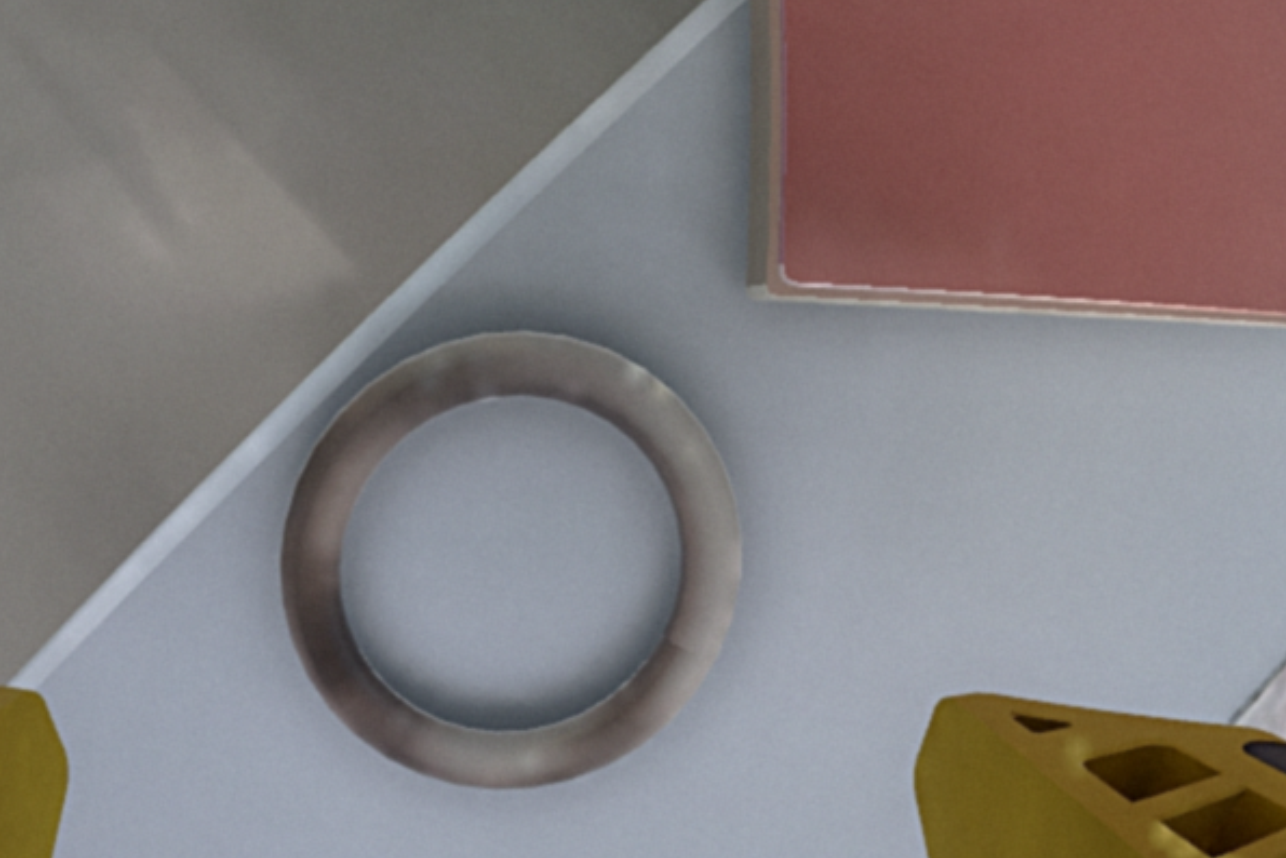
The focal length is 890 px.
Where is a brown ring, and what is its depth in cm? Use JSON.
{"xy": [351, 692], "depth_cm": 12.6}
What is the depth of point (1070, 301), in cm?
12.4
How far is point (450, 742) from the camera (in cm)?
12.7
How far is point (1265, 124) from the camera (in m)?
0.124
